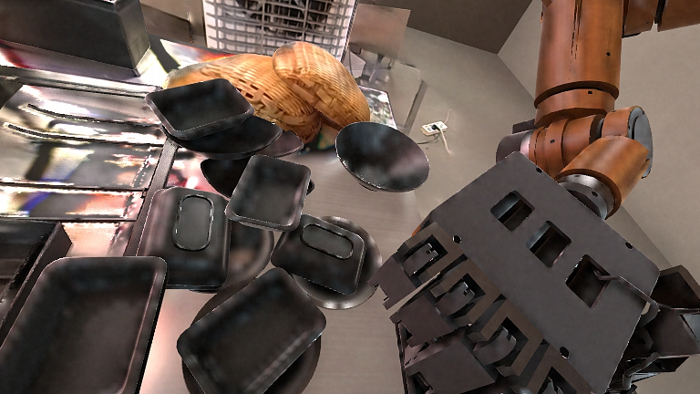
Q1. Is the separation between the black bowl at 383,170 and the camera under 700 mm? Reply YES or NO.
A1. YES.

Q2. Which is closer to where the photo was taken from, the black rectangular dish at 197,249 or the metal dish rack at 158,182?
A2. The black rectangular dish.

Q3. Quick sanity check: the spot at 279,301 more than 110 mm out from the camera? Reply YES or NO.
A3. YES.

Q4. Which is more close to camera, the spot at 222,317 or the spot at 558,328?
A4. The spot at 558,328.

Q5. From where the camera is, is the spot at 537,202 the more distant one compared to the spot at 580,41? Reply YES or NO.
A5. NO.

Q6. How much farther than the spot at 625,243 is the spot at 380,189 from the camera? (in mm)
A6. About 140 mm.

